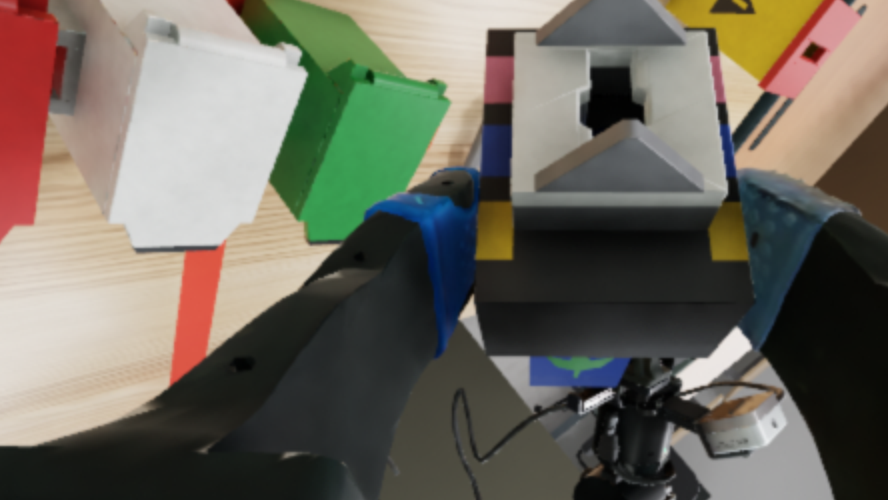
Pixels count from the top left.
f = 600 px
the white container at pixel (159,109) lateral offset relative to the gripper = 5 inches left
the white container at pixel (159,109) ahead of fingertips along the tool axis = 2 inches
